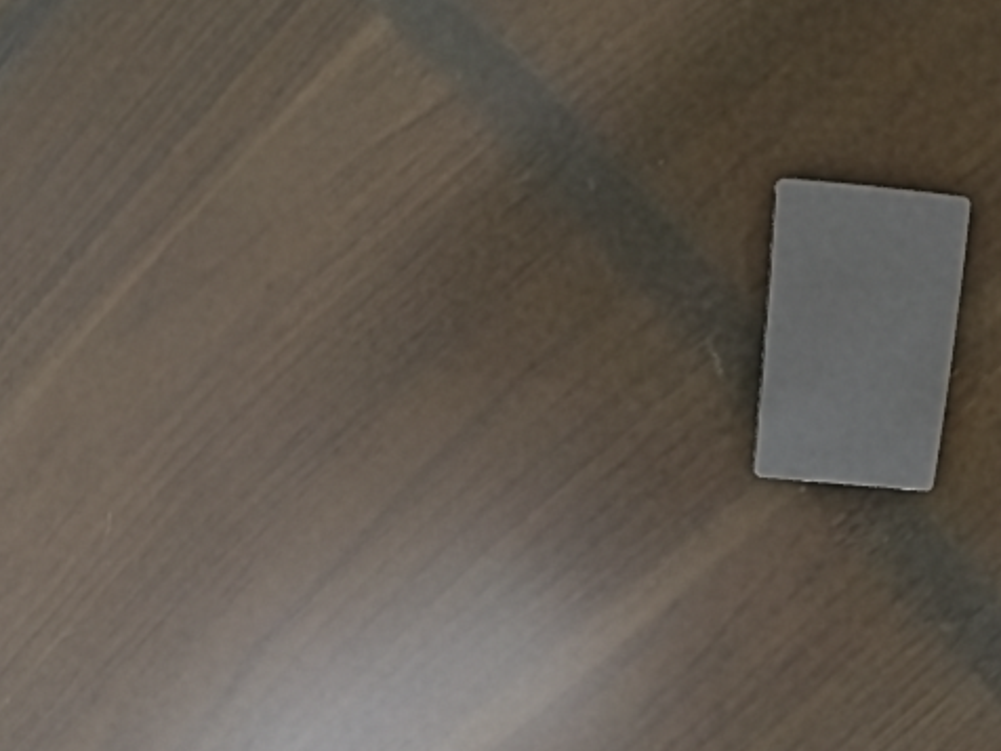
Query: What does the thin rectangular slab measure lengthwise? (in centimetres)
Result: 8.2
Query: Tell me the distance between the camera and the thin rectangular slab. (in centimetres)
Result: 27.2
